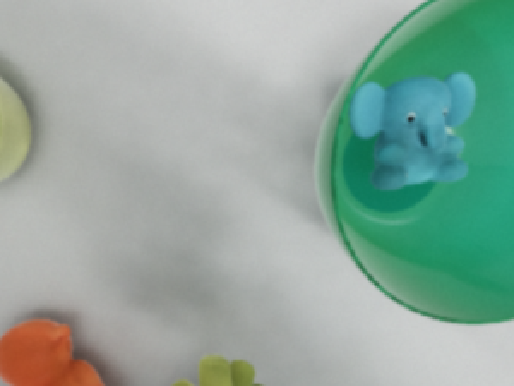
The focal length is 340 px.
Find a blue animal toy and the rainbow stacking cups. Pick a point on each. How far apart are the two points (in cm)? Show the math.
Blue animal toy: pixel (408, 122), depth ≈ 19.1 cm
Rainbow stacking cups: pixel (11, 115), depth ≈ 18.3 cm
Gap in the image plane ≈ 21.9 cm
Depth gap = 19.1 − 18.3 = 0.8 cm
Total distance = √(gap in the image plane² + depth gap²) = √(21.9² + 0.8²) = 21.9 cm
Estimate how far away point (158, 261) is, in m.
0.234
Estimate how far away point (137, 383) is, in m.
0.248
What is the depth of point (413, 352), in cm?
25.4
